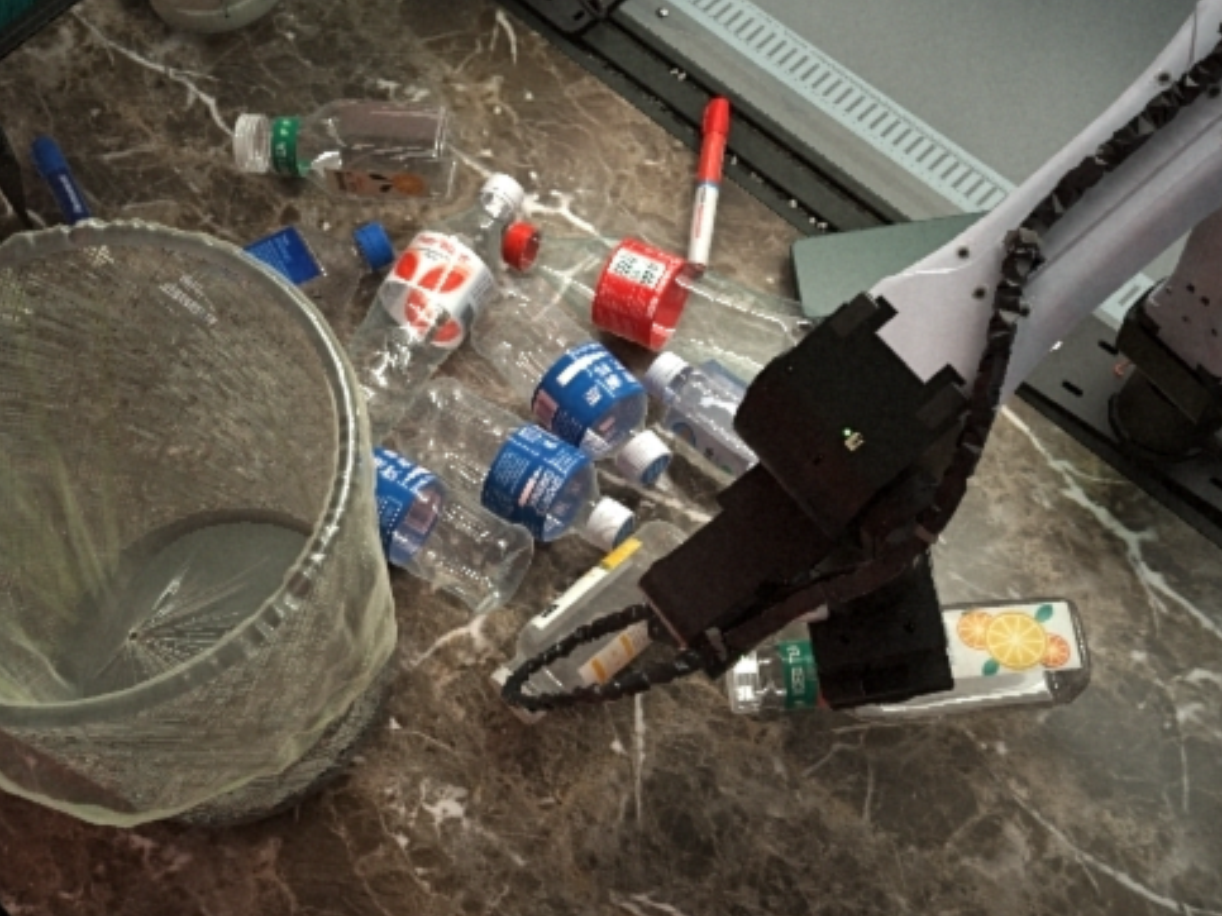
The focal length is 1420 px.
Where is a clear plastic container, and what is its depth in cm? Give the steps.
Location: (373, 137)
Edge pixels: (253, 143), (460, 156)
Span in pixels = sqrt((460 - 253)^2 + (156 - 143)^2) = 207 px
Real span: about 15.2 cm
Depth = focal length * real span / span in pixels = 1420 * 15.2 / 207 = 104.3 cm
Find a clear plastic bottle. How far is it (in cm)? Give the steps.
Location: (527, 489)
Edge pixels: (407, 408), (591, 513)
Span in pixels = sqrt((591 - 407)^2 + (513 - 408)^2) = 212 px
Real span: about 13.9 cm
Depth = focal length * real span / span in pixels = 1420 * 13.9 / 212 = 93.1 cm
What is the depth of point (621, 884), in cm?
85.8
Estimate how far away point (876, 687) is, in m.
0.712
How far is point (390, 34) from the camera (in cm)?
111.4
